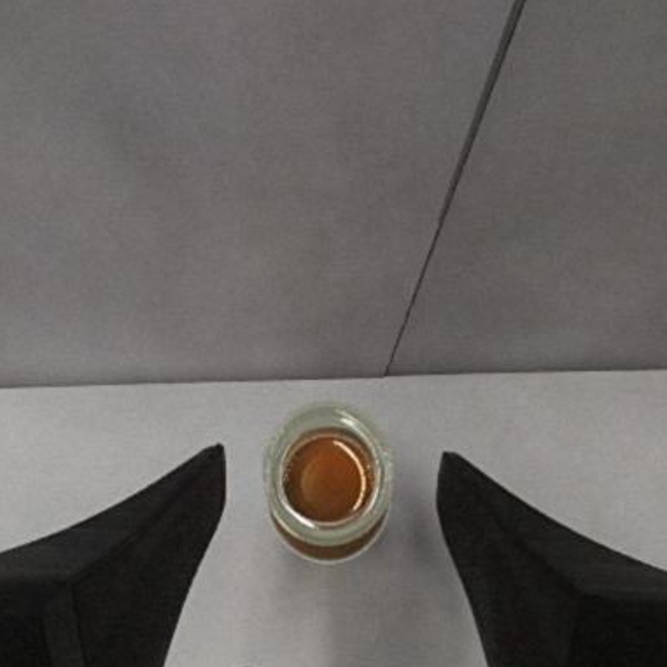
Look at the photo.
what is distance between the orange juice bottle at <354, 475> and the spot at <217, 475>
Give it in inches. Leave out the unit.
2.0
is the camera less than 7 in away from the spot at <366, 319>
Return a boolean.
False
Give the depth of the orange juice bottle at <354, 475> relative to the camera. Give it in inches. Leave out the unit.
5.1
please estimate depth for the spot at <487, 293>
Give it in inches. Leave out the unit.
8.3
Compute the depth of the spot at <636, 426> in camera coordinates. Give it in inches. Leave out the unit.
11.3
The spot at <30, 368> — depth, in inches? Leave out the unit.
10.8
Depth estimate for the spot at <217, 475>, please. Give it in inches. Leave out the unit.
4.2
